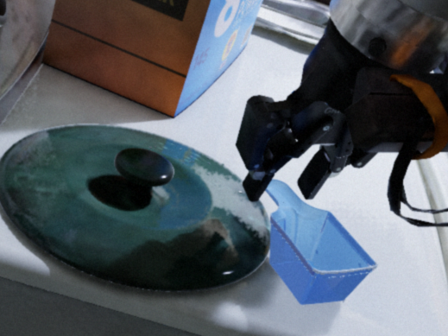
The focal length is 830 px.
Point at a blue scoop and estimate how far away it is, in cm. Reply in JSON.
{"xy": [316, 254], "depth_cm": 70.9}
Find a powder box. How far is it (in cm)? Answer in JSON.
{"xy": [138, 28], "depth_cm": 86.3}
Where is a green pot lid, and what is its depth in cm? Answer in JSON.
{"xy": [104, 195], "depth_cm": 70.7}
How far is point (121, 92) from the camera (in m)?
0.899
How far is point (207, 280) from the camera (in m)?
0.649
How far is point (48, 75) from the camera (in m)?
0.905
